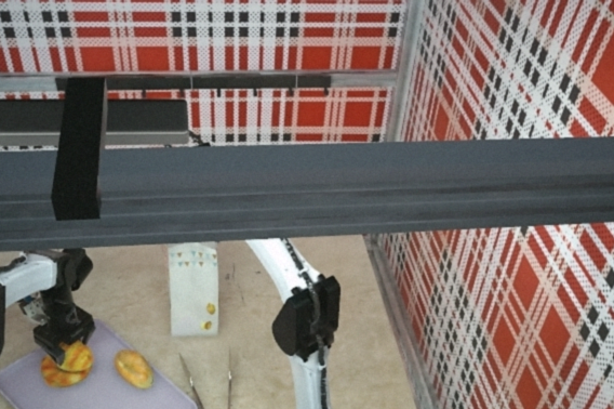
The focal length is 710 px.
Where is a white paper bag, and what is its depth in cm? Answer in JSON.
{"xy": [198, 271], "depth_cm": 151.7}
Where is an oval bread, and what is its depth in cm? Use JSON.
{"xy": [144, 377], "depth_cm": 151.1}
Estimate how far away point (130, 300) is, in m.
1.711
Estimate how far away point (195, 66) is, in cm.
158.4
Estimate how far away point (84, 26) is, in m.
1.473
